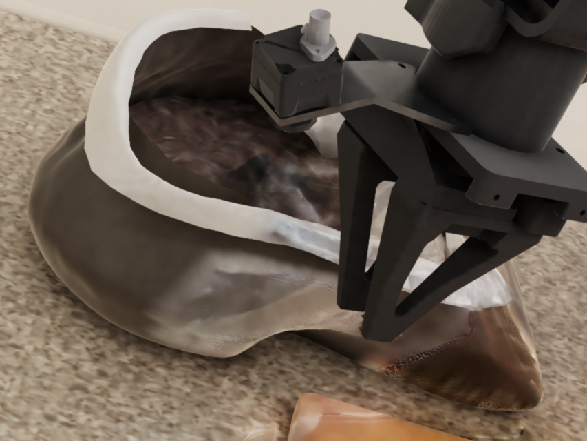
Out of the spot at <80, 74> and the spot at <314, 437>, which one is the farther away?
spot at <80, 74>

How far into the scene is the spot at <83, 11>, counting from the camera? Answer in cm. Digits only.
126.3

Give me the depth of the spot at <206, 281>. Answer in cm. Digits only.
92.5

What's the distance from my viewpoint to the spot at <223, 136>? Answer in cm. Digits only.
108.3

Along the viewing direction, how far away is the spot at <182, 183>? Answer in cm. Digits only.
92.3

